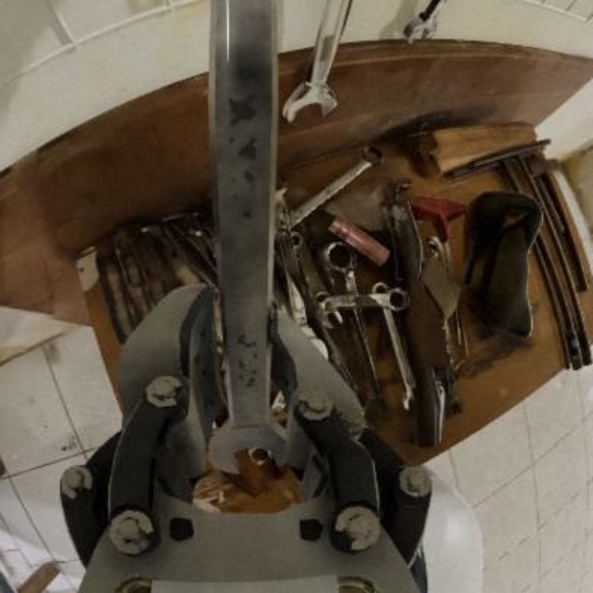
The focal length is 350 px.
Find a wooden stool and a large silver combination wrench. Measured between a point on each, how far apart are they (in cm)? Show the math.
Wooden stool: pixel (39, 580), depth ≈ 63.0 cm
Large silver combination wrench: pixel (241, 85), depth ≈ 7.2 cm
Gap across the image ≈ 96.2 cm
Depth gap = 63.0 - 7.2 = 55.8 cm
Straight-line distance = sqrt(gap across the image^2 + depth gap^2) = sqrt(96.2^2 + 55.8^2) = 111.2 cm
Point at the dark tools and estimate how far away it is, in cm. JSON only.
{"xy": [109, 262], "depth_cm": 31.8}
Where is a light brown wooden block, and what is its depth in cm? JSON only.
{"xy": [471, 143], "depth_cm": 31.3}
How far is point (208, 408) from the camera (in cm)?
12.3
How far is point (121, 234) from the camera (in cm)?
32.0
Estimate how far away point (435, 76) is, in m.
0.260
